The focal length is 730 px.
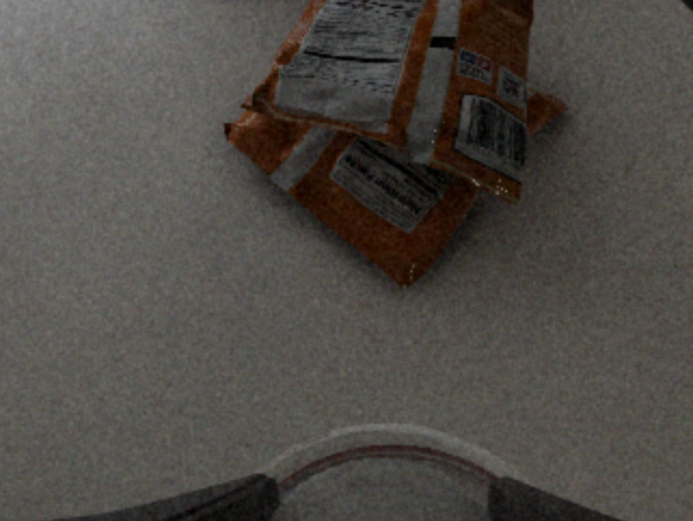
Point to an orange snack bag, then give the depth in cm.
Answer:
(398, 70), 32.9 cm

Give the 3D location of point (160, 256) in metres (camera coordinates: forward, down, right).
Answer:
(0.370, -0.001, -0.096)

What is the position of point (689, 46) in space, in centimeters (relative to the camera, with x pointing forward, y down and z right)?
(42.1, -13.5, 22.3)

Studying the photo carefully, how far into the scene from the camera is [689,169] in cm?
37.2

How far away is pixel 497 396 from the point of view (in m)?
0.319

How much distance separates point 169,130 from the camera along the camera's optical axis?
41.4cm

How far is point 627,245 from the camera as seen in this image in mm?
352

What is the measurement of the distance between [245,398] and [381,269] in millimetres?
89

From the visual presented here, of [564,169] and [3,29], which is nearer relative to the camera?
[564,169]

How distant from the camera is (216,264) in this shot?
1.198 ft

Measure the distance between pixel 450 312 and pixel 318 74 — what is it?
0.419 feet

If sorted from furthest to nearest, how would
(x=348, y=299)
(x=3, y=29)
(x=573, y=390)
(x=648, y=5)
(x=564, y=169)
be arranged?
(x=3, y=29), (x=648, y=5), (x=564, y=169), (x=348, y=299), (x=573, y=390)

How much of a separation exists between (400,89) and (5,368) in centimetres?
24.0

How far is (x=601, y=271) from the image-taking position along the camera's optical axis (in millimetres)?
346

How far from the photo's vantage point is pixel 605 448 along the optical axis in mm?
301

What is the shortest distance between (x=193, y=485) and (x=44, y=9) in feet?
1.200

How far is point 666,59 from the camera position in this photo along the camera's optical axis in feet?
1.365

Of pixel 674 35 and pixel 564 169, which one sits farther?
pixel 674 35
